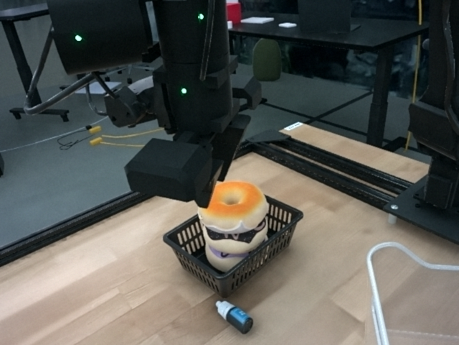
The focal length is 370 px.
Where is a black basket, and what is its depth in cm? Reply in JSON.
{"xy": [206, 270], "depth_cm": 40.4}
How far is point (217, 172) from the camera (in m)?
0.326
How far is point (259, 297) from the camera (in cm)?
43.4
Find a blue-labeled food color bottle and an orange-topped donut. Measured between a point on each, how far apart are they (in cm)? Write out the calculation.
Blue-labeled food color bottle: at (237, 319), depth ≈ 39.0 cm
Orange-topped donut: at (226, 212), depth ≈ 42.0 cm
Gap across the image ≈ 11.0 cm
Depth gap = 42.0 - 39.0 = 3.0 cm
Straight-line distance = √(gap across the image² + depth gap²) = √(11.0² + 3.0²) = 11.4 cm
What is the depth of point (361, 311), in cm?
40.7
